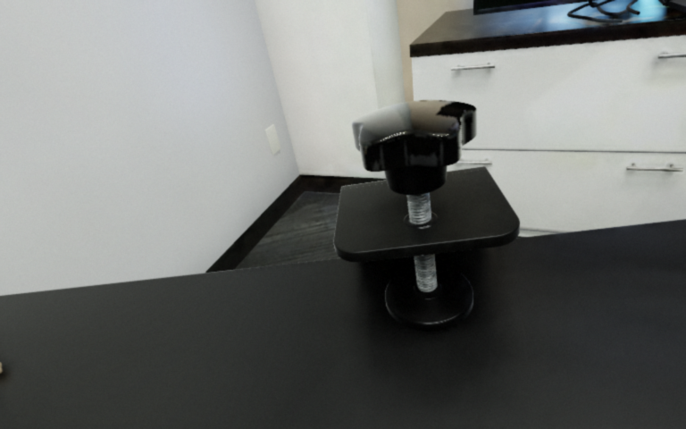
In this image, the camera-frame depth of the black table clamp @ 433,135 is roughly 12.6 centimetres.
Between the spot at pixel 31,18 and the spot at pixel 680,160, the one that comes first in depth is the spot at pixel 31,18.
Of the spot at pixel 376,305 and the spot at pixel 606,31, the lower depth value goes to the spot at pixel 376,305.
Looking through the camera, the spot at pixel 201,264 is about 142.9 centimetres away.
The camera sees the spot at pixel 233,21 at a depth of 148.1 centimetres.
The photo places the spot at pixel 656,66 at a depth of 102.9 centimetres.
